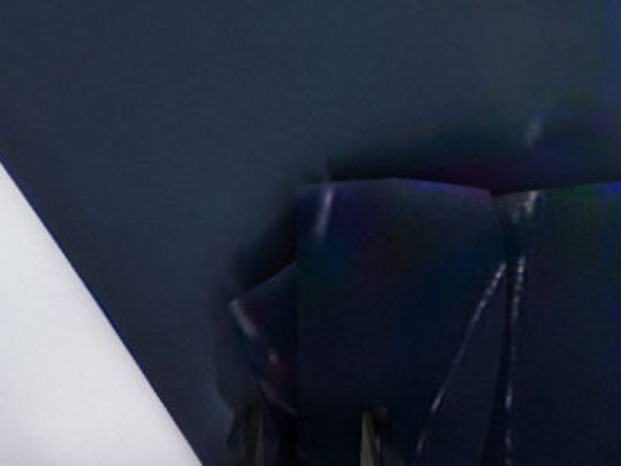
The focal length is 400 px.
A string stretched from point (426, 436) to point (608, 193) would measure 9.9 cm.
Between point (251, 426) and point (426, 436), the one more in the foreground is point (251, 426).
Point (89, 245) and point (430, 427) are 13.2 cm apart.
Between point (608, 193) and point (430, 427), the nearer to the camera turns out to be point (608, 193).
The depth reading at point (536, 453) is 15.3 cm.
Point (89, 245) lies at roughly 13.1 cm from the camera.
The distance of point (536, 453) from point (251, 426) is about 11.2 cm.
